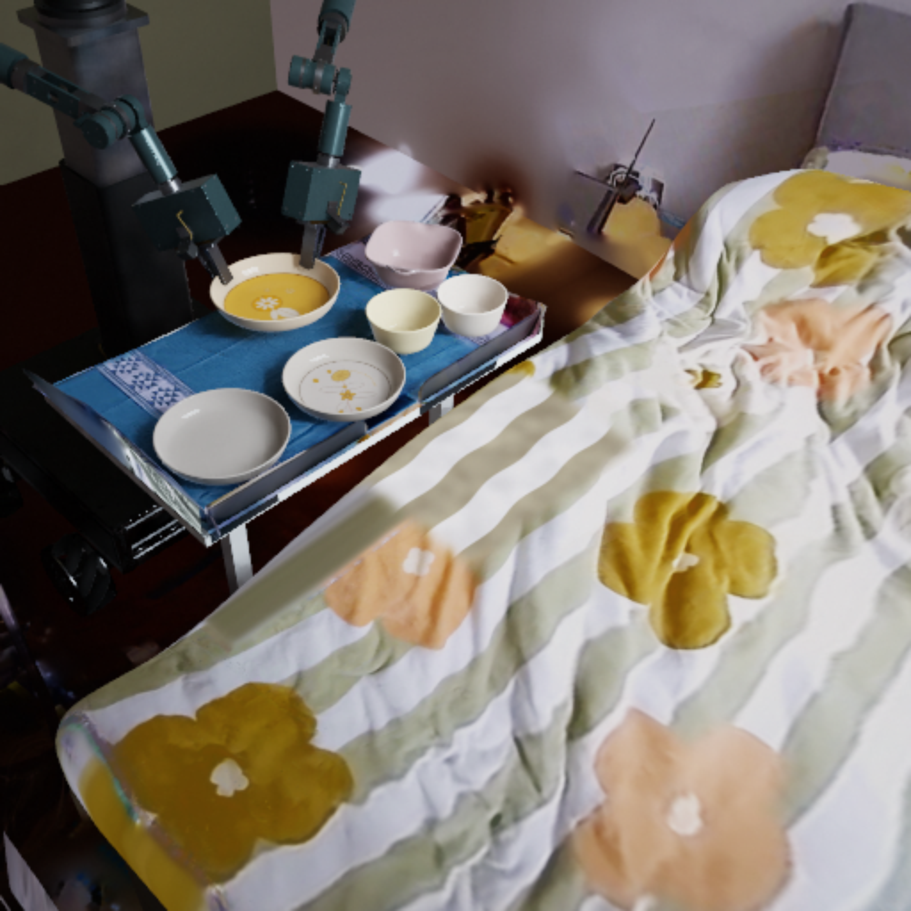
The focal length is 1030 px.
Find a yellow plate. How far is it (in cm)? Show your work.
Pixel: (271, 294)
Endpoints: (209, 292), (337, 292)
Size in the image = 337 - 209 = 128 px
Real size ≈ 20.1 cm
Depth = focal length × real size / size in the image = 1030 × 20.1 / 128 = 161.7 cm
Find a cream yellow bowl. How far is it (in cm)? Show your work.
Pixel: (394, 319)
Endpoints: (368, 321), (439, 321)
Size in the image = 439 - 368 = 71 px
Real size ≈ 11.1 cm
Depth = focal length × real size / size in the image = 1030 × 11.1 / 71 = 161.0 cm
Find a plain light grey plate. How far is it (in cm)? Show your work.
Pixel: (244, 449)
Endpoints: (153, 436), (290, 436)
Size in the image = 290 - 153 = 137 px
Real size ≈ 18.7 cm
Depth = focal length × real size / size in the image = 1030 × 18.7 / 137 = 140.6 cm
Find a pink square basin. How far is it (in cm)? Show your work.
Pixel: (410, 249)
Endpoints: (365, 249), (453, 261)
Size in the image = √((453 - 365)² + (261 - 249)²) = 89 px
Real size ≈ 15.9 cm
Depth = focal length × real size / size in the image = 1030 × 15.9 / 89 = 184.0 cm
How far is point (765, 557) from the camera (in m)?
1.55
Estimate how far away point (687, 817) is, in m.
1.24
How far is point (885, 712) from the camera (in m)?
1.34
